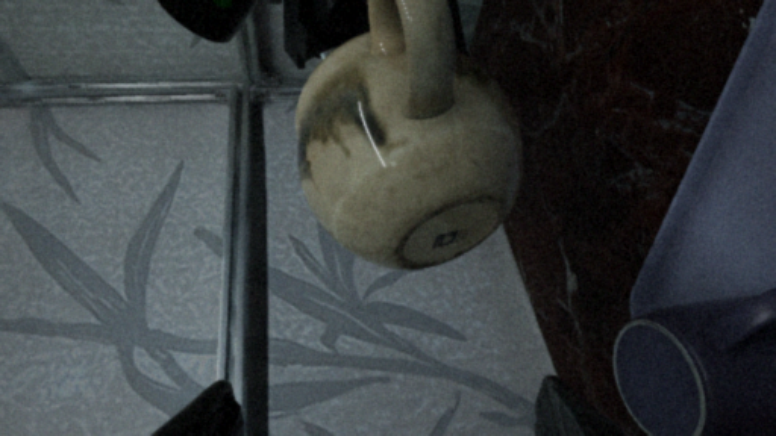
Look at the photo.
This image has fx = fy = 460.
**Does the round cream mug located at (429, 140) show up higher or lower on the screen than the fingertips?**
higher

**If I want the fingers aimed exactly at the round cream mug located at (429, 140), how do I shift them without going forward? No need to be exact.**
2 cm right, then 4 cm up

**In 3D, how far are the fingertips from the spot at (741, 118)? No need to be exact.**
approximately 32 cm

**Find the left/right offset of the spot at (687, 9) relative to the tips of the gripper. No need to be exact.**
22 cm right

